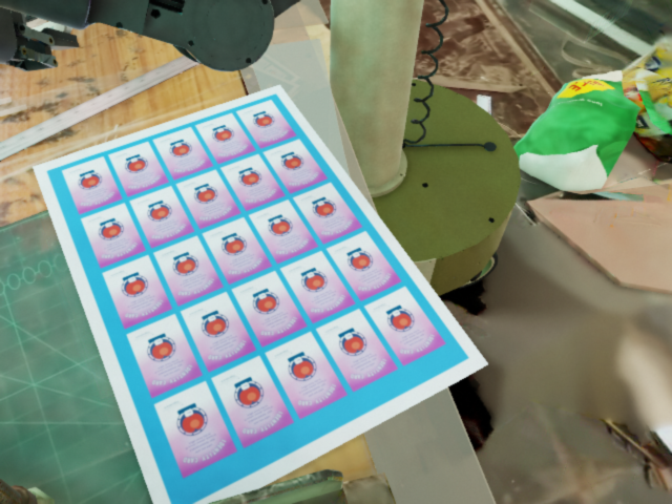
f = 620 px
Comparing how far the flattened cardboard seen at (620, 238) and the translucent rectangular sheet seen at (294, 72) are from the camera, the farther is the flattened cardboard.
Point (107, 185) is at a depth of 748 mm.
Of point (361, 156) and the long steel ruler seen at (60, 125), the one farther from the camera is point (361, 156).
